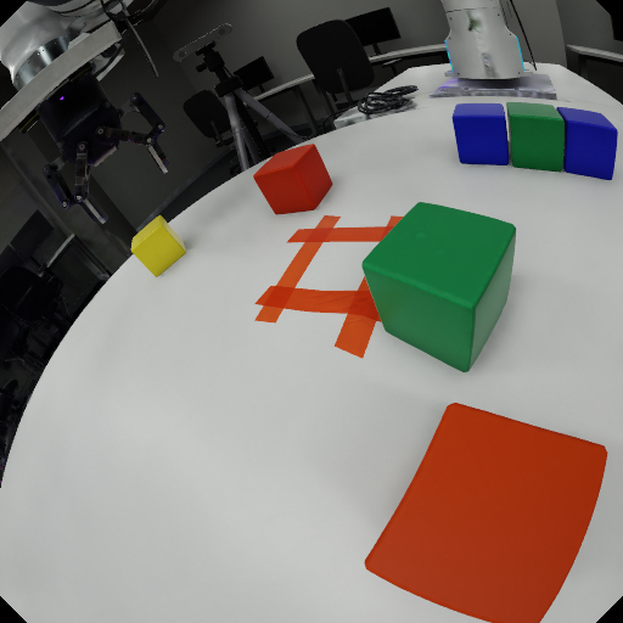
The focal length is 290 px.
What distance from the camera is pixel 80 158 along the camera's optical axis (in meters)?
0.207

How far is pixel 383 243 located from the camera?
115 mm

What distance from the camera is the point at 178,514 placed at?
0.400 ft

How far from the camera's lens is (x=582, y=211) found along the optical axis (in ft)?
0.443

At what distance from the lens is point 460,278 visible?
8.9 centimetres

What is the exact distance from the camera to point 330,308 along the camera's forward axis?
0.572 ft

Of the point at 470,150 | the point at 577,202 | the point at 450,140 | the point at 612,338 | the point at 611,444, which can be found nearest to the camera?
the point at 611,444

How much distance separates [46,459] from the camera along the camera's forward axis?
0.650 ft

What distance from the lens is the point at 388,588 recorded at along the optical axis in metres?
0.072

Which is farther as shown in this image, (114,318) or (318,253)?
(114,318)

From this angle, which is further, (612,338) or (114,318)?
(114,318)

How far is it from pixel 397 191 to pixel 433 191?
33 mm

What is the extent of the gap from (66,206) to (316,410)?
0.332 m

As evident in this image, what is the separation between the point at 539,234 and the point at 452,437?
0.160 m

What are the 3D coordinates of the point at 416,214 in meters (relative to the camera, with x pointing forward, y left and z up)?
(0.119, -0.047, 0.043)

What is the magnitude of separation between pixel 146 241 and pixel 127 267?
6.74 inches

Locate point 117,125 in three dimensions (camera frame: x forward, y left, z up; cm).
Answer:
(21.5, 20.6, 19.7)
